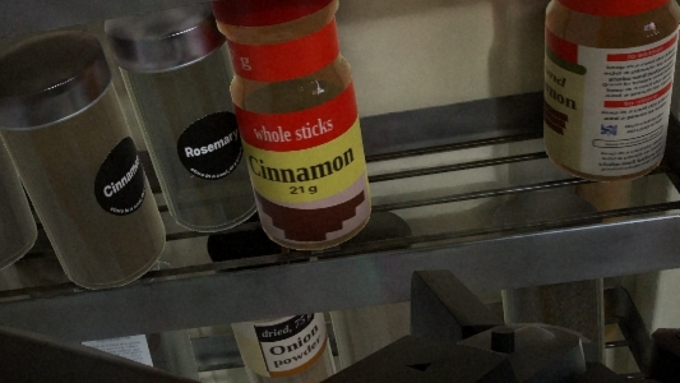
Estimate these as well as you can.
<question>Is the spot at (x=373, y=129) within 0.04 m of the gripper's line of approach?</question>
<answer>No.</answer>
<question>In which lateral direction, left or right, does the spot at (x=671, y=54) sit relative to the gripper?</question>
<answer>right</answer>
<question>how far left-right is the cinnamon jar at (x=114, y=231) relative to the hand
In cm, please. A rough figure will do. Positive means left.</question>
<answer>4</answer>
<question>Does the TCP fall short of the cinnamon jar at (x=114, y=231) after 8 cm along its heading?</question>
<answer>Yes.</answer>
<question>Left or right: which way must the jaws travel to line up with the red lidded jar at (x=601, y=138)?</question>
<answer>right</answer>
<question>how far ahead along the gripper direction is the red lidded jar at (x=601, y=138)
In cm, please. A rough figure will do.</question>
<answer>12</answer>
